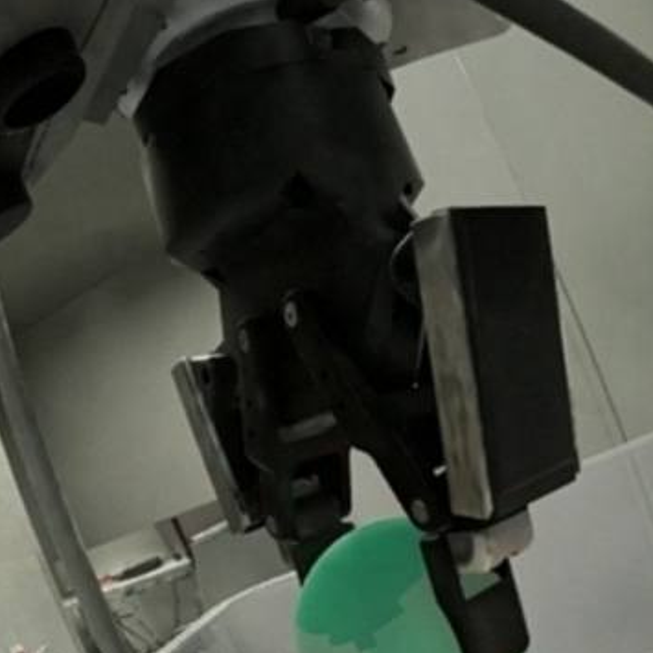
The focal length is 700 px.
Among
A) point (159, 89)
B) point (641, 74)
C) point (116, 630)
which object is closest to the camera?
point (641, 74)

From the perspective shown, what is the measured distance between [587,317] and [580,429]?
0.19 meters

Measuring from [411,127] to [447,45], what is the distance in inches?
39.89

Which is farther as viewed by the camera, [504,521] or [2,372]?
[2,372]

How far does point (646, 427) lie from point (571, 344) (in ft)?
0.61

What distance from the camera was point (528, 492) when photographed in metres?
0.14

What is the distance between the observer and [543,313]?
5.53 inches

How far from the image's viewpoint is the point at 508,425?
0.13 meters

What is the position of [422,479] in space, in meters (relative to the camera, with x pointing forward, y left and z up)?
(0.148, -0.021, -0.033)

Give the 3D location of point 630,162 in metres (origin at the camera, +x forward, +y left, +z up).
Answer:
(1.088, -0.500, 0.289)

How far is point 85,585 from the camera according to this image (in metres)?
0.58

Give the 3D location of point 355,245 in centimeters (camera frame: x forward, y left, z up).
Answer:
(15.9, -0.6, 1.8)

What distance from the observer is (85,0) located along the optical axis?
0.12 m

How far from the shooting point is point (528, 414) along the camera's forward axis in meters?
0.14

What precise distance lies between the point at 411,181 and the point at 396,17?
60mm

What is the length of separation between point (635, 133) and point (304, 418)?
1.10 m

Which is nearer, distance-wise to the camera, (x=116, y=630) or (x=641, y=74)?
(x=641, y=74)

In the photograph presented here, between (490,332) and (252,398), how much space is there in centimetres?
8.4

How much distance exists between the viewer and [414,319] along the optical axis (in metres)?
0.17

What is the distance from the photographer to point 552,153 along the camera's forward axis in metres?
1.12

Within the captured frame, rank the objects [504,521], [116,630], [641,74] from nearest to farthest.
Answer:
[641,74] < [504,521] < [116,630]

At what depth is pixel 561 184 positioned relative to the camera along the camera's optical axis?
1118mm

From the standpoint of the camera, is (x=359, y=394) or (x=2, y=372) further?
(x=2, y=372)
